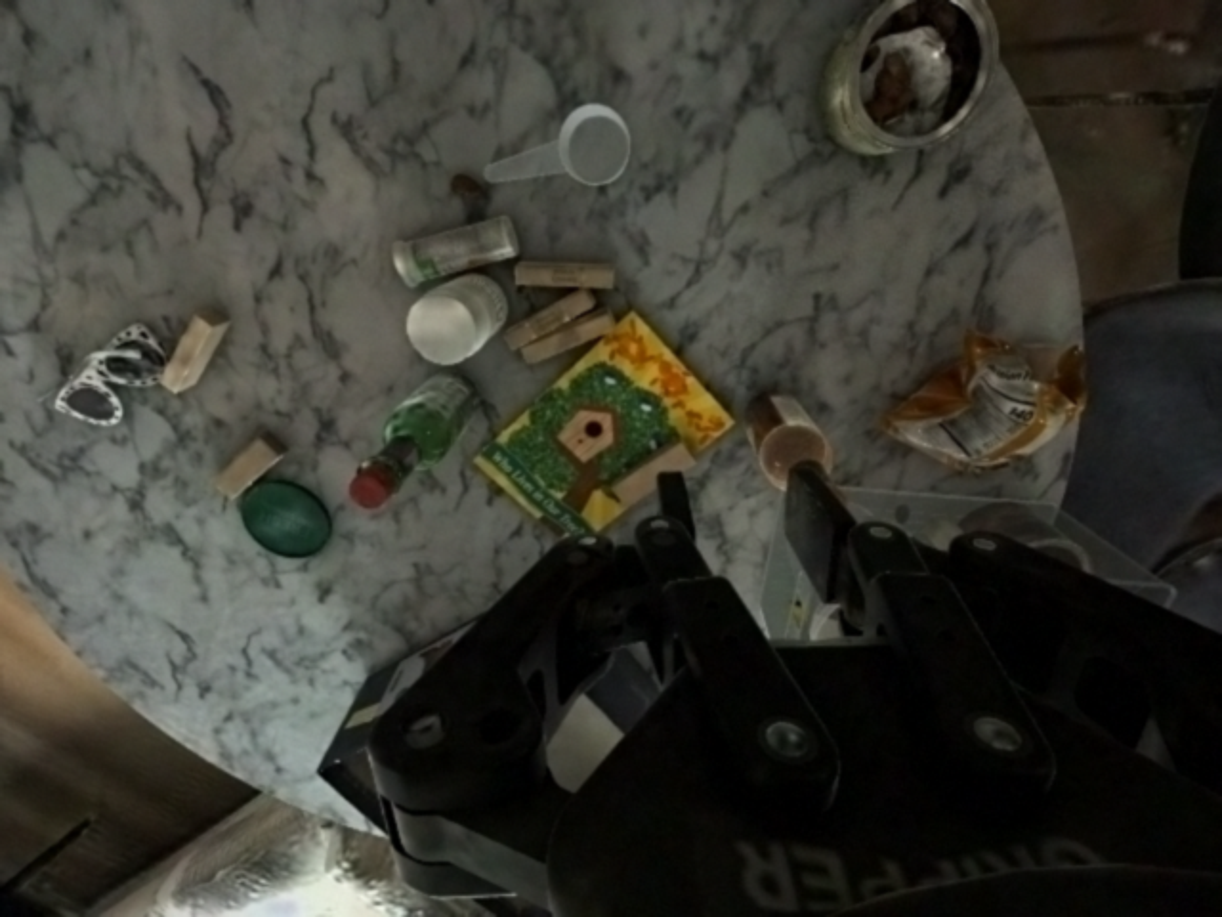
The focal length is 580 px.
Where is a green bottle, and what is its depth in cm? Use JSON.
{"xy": [419, 446], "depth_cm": 39.0}
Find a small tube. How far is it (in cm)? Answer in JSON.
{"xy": [436, 249], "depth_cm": 42.2}
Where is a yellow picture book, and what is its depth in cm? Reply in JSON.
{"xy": [554, 463], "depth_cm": 51.4}
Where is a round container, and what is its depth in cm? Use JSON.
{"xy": [982, 35], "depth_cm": 33.3}
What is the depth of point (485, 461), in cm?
51.6
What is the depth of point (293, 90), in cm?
41.0
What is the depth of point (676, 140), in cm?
41.3
